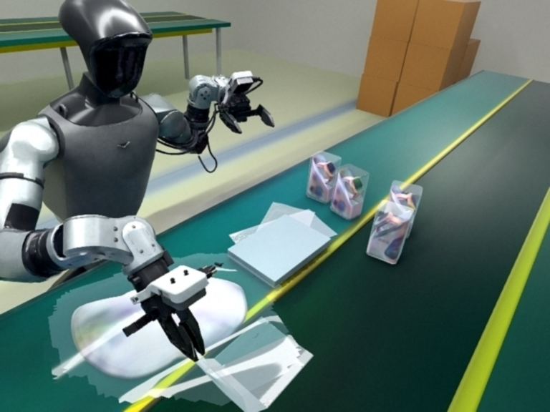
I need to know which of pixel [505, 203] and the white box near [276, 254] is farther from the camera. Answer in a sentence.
Between pixel [505, 203] and the white box near [276, 254], the object deeper in the scene is pixel [505, 203].
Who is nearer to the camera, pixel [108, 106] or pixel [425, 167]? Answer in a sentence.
Checking pixel [108, 106] against pixel [425, 167], the one with less depth is pixel [108, 106].
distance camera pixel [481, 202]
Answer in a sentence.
From the viewpoint of this photo, pixel [481, 202] is 114.3 cm away.
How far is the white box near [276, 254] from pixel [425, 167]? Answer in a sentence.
The distance of the white box near [276, 254] from pixel [425, 167] is about 74.8 cm.
